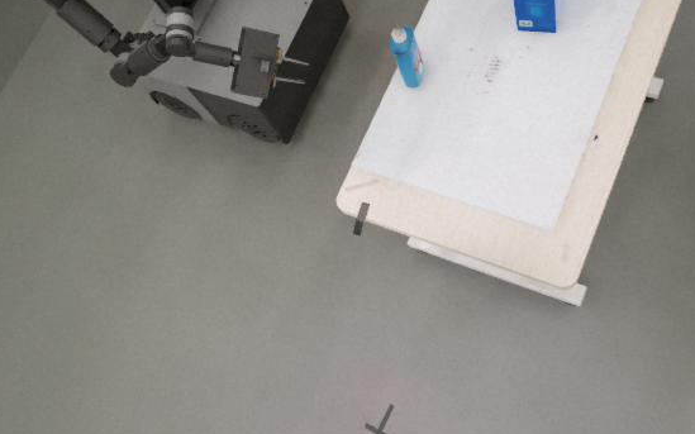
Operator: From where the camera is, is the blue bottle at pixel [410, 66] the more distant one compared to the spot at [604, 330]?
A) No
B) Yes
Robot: A) No
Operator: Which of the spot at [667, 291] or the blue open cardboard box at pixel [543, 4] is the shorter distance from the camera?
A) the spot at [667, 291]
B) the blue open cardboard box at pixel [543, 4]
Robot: B) the blue open cardboard box at pixel [543, 4]
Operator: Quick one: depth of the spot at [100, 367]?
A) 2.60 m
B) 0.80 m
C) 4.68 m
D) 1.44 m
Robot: A) 2.60 m
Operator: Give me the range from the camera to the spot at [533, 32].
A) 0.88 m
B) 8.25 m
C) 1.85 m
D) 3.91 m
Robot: C) 1.85 m
